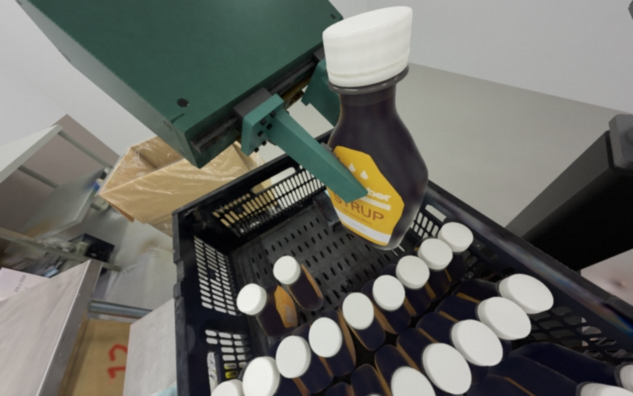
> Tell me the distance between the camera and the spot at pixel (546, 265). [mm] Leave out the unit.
199
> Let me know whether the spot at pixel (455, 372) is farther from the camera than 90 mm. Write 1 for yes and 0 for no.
1
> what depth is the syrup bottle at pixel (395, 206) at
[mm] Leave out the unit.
121
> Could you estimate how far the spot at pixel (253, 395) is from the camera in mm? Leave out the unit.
198
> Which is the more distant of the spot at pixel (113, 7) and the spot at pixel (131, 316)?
spot at pixel (131, 316)
